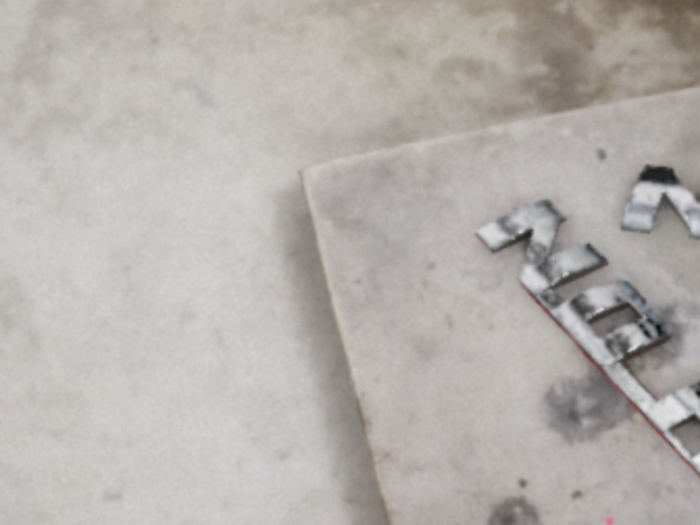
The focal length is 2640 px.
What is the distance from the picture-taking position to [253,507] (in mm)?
1142

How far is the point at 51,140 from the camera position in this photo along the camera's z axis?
1272 mm

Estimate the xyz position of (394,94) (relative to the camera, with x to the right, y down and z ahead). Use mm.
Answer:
(21, -80, 1265)

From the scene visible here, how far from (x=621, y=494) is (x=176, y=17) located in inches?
14.56

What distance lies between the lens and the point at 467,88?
1.26m

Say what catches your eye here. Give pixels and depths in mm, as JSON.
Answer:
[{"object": "silver letter strip", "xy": [501, 234], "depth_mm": 1159}]

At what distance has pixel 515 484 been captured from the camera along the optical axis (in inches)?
42.93

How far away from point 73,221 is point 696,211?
0.29 meters

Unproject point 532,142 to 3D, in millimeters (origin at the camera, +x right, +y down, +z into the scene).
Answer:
(83, -54, 1194)

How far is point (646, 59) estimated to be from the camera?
1261 mm

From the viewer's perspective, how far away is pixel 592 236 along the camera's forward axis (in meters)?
1.16

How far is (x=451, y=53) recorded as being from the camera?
4.188 ft

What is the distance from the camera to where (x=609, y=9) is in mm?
1282
